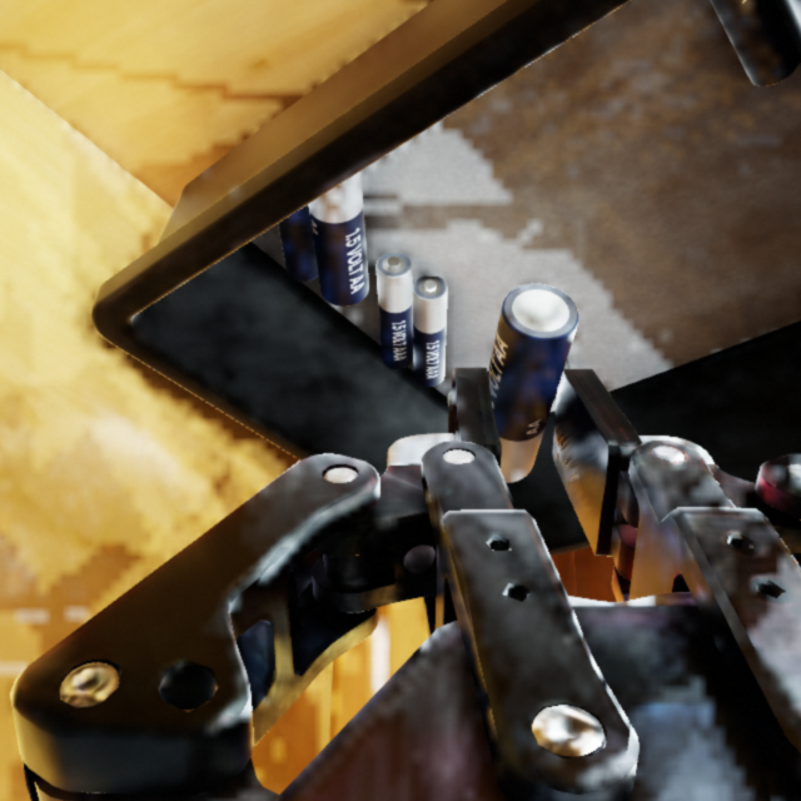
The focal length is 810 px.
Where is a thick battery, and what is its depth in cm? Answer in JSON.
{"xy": [537, 341], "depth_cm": 14.1}
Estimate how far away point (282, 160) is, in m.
0.156
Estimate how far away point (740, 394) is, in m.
0.249
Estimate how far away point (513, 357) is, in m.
0.147
